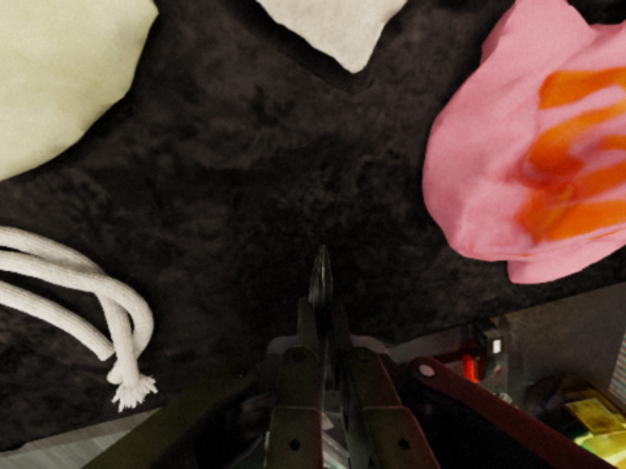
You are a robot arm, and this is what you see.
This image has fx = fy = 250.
Question: distance from camera to the point at x=204, y=119?
a: 15.1 cm
b: 10.5 cm
c: 21.8 cm
Answer: a: 15.1 cm

Question: Distance of the point at x=74, y=16 relative to the point at x=48, y=198?
a: 89.6 cm
b: 45.3 cm
c: 11.6 cm
d: 22.9 cm
Answer: c: 11.6 cm

Question: Need to know if the point at x=48, y=198 is further from the camera than the point at x=3, y=309.
a: No
b: Yes
Answer: a: No

Question: Find the real distance, not the image one, between the point at x=373, y=356 and the point at x=188, y=99.
a: 16.6 cm
b: 30.2 cm
Answer: a: 16.6 cm

Question: Which of the point at x=373, y=356 and the point at x=188, y=99 is at the greater distance from the camera?
a: the point at x=188, y=99
b: the point at x=373, y=356
Answer: a: the point at x=188, y=99

Question: depth of the point at x=488, y=291
a: 22.6 cm
b: 47.0 cm
c: 97.8 cm
Answer: a: 22.6 cm

